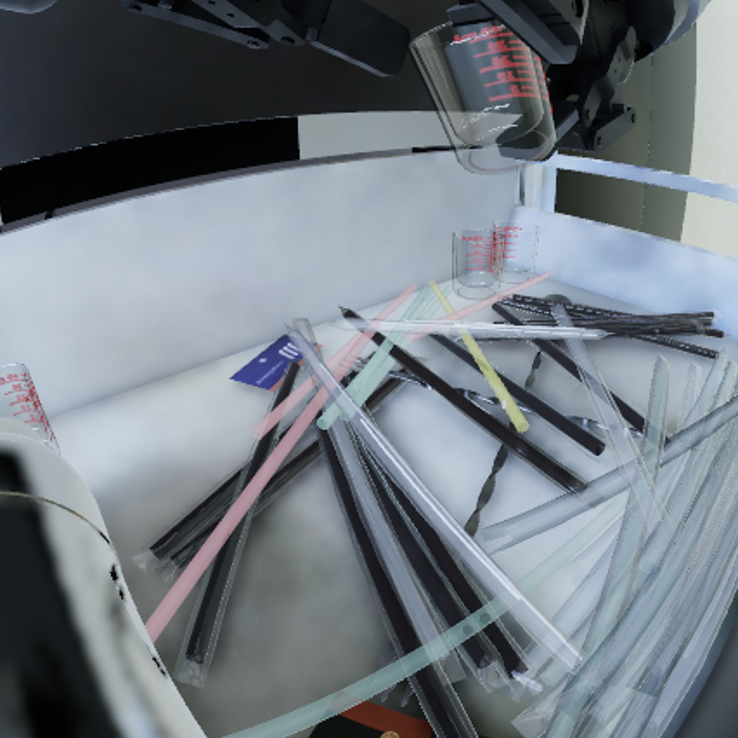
- depth of the pale green straw at (461, 629)
- roughly 11.5 cm
- depth of the surface at (279, 679)
- roughly 11.8 cm
- depth of the black straw at (208, 615)
- roughly 12.5 cm
